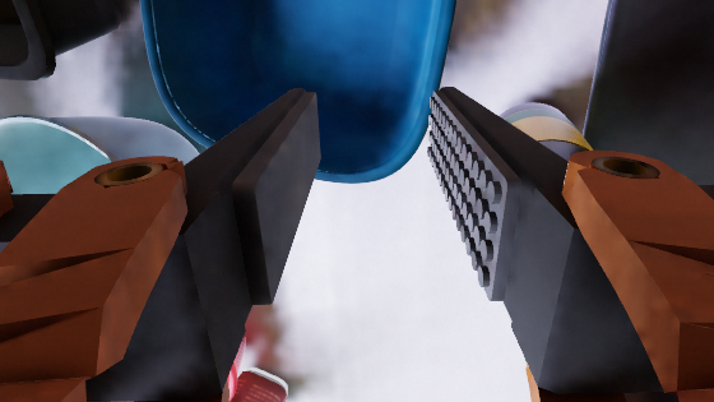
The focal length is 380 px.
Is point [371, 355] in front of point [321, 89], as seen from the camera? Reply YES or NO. NO
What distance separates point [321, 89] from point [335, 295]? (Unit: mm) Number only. 207
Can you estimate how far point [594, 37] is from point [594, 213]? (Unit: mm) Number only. 256
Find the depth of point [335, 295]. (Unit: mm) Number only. 392
